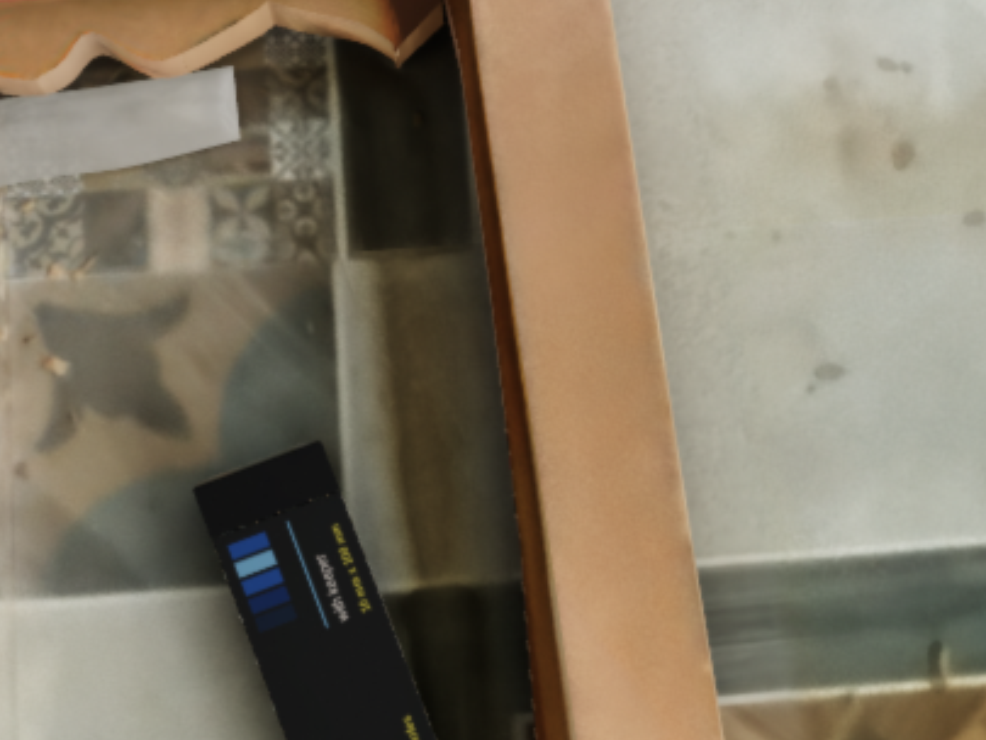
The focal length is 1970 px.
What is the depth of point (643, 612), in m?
0.69
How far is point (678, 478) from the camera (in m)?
0.70
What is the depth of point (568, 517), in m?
0.69
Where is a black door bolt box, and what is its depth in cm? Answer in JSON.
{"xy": [337, 697], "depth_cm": 68.3}
